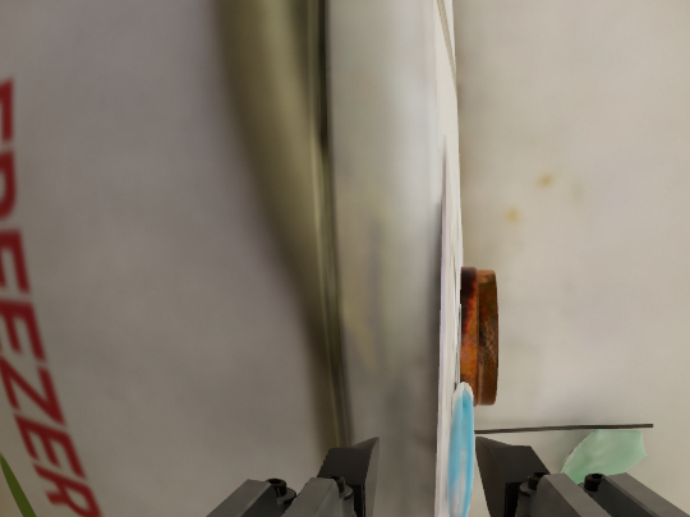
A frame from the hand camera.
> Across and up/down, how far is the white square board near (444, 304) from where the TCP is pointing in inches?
0.3 in right / 2.1 in up
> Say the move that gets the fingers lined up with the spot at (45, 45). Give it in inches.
9.4 in left / 8.1 in up
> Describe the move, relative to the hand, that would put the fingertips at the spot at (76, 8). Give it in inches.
8.3 in left / 8.7 in up / 0.9 in forward
